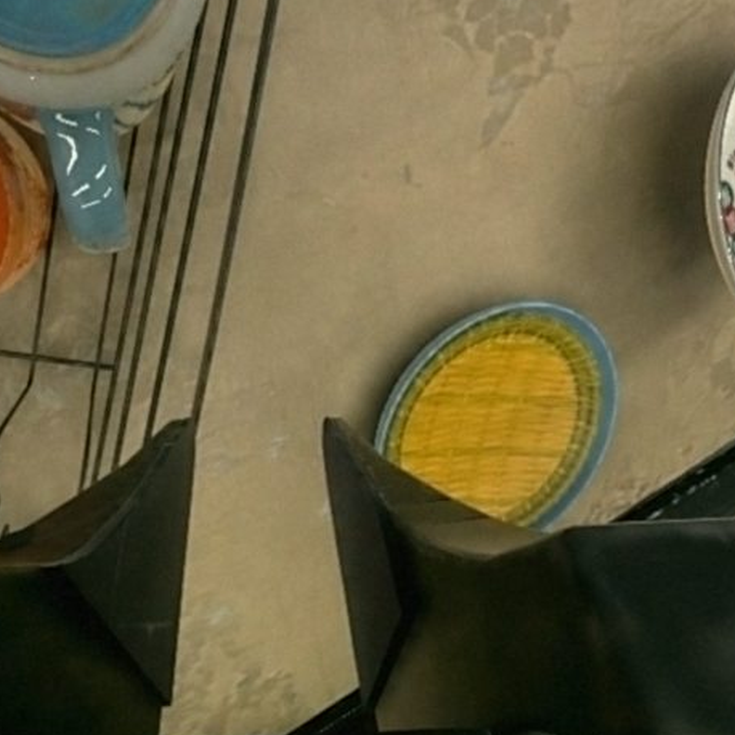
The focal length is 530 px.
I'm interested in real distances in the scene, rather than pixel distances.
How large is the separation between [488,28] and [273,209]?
165mm

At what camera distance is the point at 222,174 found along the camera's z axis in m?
0.28

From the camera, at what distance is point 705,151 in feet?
1.42

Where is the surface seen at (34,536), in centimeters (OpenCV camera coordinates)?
(-4.9, 2.5, 7.0)

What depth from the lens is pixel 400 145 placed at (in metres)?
0.32

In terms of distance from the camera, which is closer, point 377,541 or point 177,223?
point 377,541

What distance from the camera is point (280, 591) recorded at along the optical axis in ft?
1.27

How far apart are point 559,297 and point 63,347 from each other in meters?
0.34

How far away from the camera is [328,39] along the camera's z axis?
0.28 m

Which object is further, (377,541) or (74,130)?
(74,130)

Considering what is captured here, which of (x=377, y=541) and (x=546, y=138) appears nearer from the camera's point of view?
(x=377, y=541)

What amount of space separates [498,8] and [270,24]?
0.21 m

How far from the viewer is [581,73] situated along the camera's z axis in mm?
362

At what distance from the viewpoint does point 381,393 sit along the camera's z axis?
37.2 centimetres

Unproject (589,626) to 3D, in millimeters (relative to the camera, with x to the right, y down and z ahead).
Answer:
(13, 17, 37)

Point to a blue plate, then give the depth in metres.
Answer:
(594,461), 0.447 metres

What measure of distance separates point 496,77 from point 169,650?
34.8 cm

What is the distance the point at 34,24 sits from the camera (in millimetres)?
115
